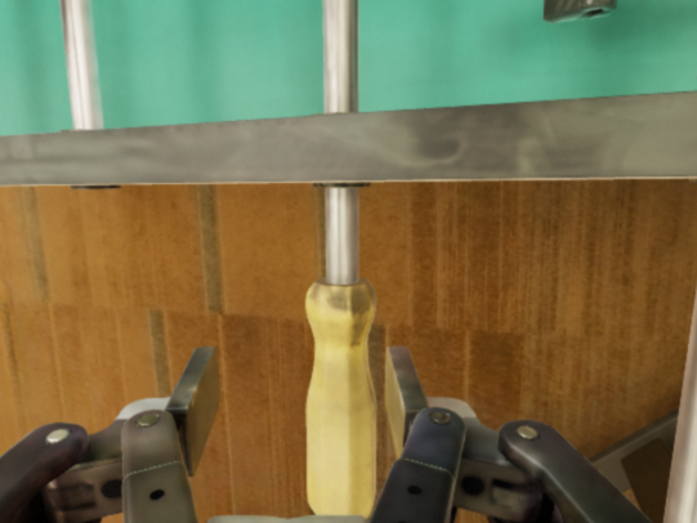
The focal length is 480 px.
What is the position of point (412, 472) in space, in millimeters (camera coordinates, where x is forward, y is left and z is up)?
(91, -12, -40)

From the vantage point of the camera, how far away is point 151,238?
126.4cm

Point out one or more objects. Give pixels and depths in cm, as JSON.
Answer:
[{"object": "foosball rod", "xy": [336, 352], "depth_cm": 22.7}]

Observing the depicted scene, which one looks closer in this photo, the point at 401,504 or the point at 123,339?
the point at 401,504

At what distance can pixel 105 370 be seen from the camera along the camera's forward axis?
1394 mm

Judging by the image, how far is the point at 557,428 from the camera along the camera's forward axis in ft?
3.361

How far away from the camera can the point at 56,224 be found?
4.464 feet

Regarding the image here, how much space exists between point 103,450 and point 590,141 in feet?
0.549

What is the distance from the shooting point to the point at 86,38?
0.252m

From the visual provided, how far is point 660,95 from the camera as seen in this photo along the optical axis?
0.508ft

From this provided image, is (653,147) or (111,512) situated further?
(653,147)

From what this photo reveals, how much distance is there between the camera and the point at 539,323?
100.3 cm

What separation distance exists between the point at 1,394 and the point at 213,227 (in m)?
1.063

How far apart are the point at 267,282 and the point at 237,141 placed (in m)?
0.996

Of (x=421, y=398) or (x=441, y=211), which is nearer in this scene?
(x=421, y=398)

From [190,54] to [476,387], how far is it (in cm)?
93.1

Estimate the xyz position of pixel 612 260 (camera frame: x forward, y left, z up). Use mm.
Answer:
(945, -496, -1)

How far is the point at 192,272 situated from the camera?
1.241 m
